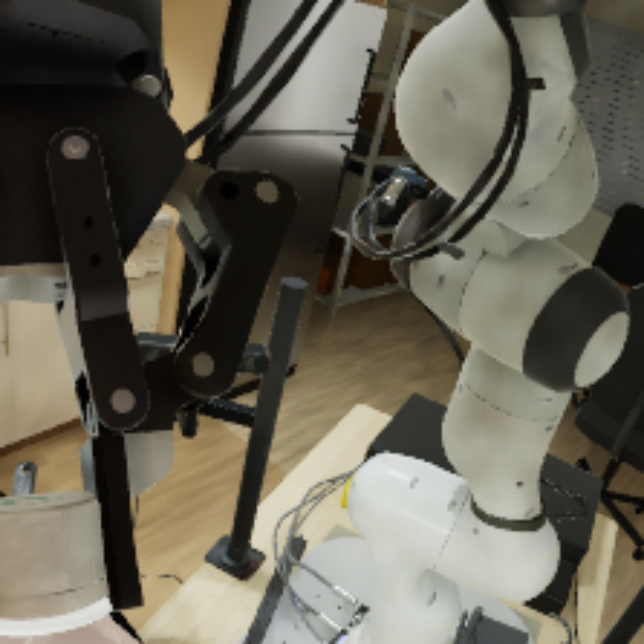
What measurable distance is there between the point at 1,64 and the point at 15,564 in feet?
0.36

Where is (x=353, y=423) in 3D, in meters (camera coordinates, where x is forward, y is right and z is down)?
(1.587, 0.073, 0.231)

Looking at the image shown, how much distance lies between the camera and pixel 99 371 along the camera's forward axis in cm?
14.0

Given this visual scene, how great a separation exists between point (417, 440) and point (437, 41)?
3.637 feet

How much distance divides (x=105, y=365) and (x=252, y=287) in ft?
0.13

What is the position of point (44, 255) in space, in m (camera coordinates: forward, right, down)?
(0.144, -0.060, -0.016)

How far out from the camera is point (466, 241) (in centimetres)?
53.2

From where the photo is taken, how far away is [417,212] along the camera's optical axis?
57.2 centimetres

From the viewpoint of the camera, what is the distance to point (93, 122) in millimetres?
156

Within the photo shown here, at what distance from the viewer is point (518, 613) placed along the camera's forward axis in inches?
44.73

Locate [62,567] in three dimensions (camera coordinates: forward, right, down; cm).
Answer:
(12.3, -5.1, 4.6)

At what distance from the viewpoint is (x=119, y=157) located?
158 millimetres

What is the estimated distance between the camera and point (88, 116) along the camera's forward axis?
0.16 meters

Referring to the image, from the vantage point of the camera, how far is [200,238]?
0.17 meters

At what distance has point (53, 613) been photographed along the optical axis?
120mm
